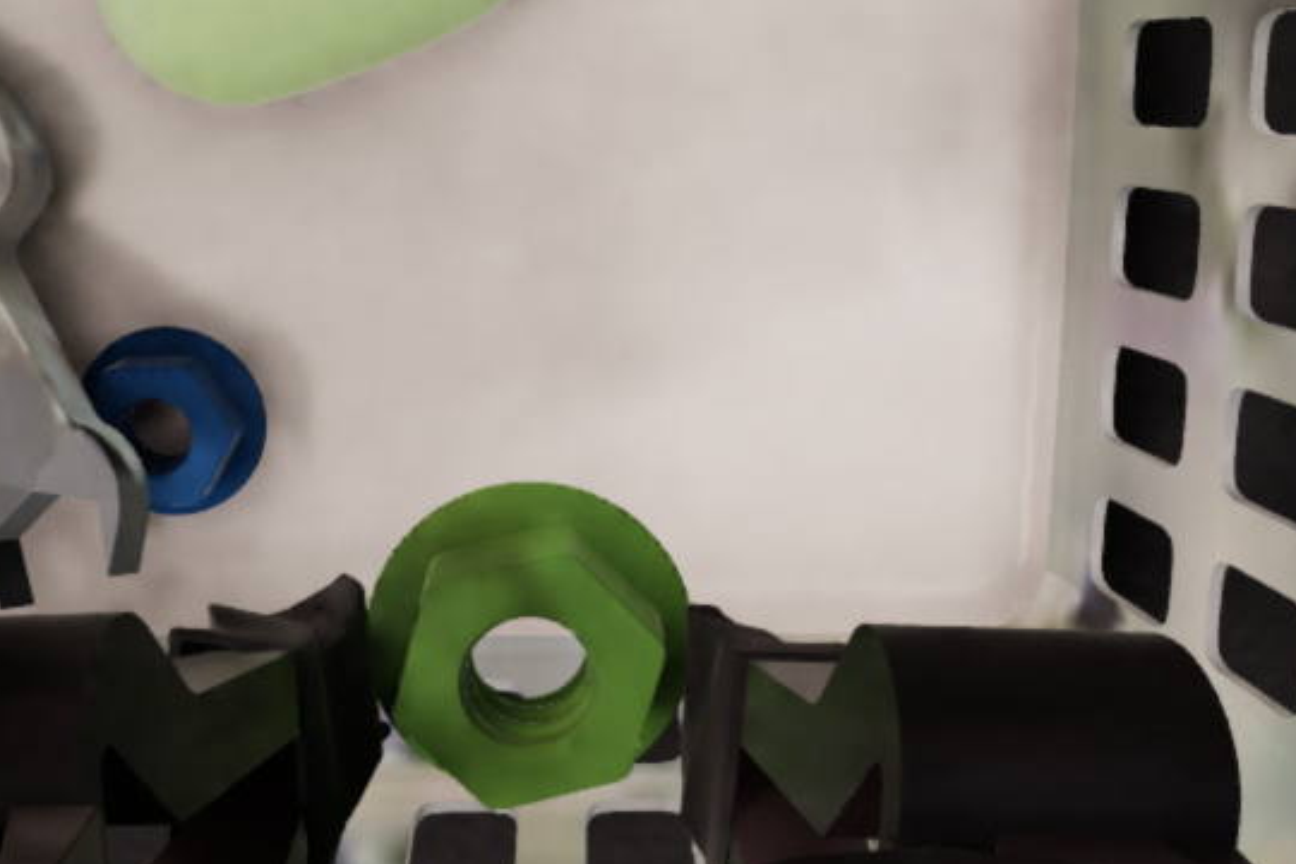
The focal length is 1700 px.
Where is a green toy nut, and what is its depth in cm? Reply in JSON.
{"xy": [466, 541], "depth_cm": 16.8}
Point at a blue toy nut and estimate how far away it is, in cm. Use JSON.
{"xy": [128, 370], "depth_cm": 27.8}
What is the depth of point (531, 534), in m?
0.165
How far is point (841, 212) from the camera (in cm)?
28.4
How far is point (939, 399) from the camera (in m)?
0.291
